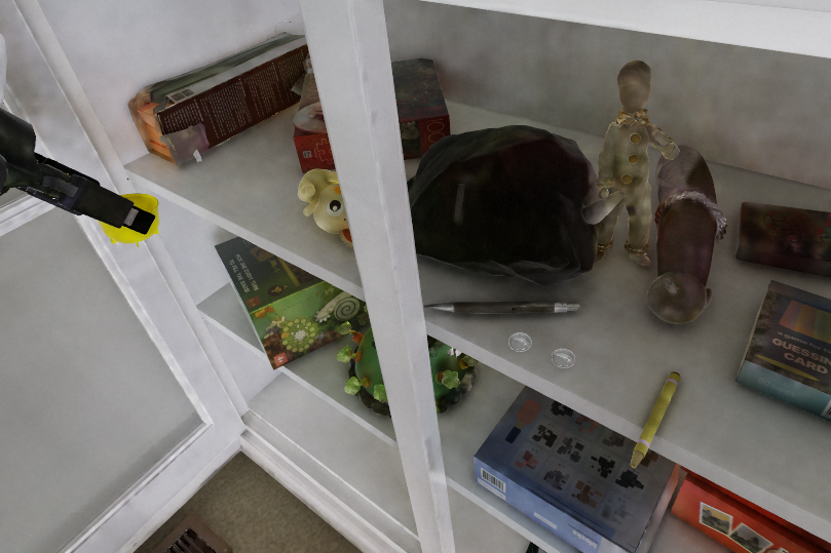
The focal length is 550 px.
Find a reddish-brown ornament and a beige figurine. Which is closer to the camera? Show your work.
Reddish-brown ornament: pixel (687, 184), depth ≈ 53.5 cm
Beige figurine: pixel (628, 140), depth ≈ 45.9 cm
Compare the depths: 45.9 < 53.5
Closer to the camera: beige figurine
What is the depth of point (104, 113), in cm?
74.2
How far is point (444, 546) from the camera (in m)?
0.777
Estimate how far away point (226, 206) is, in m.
0.678
